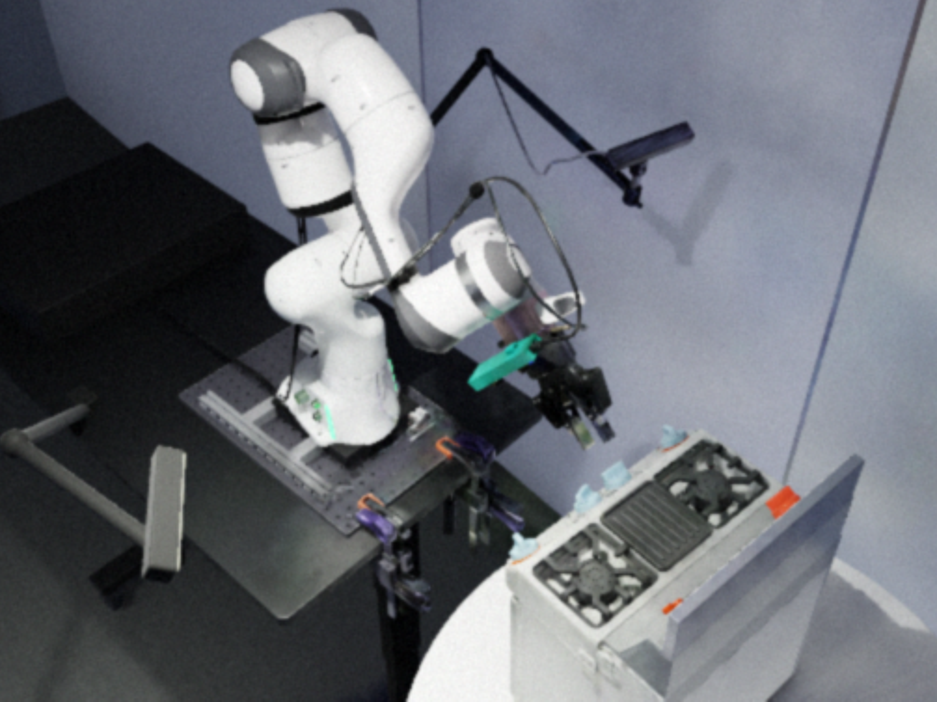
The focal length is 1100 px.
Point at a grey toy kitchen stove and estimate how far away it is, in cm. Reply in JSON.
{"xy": [733, 594], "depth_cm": 126.9}
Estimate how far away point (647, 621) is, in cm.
136.1
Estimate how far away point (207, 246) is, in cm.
226.7
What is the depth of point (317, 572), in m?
1.728
